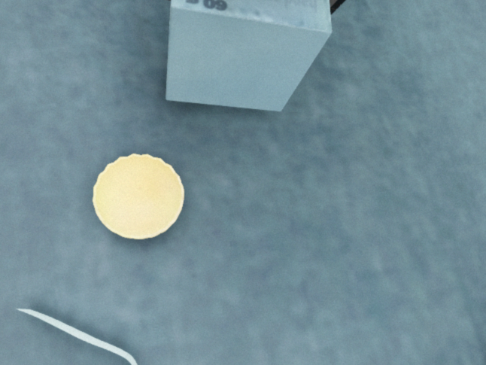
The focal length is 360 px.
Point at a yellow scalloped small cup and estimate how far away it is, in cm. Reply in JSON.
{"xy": [156, 193], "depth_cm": 21.5}
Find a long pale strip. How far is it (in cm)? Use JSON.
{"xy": [51, 320], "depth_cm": 18.1}
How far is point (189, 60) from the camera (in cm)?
17.0
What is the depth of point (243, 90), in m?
0.196
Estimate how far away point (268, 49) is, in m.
0.165
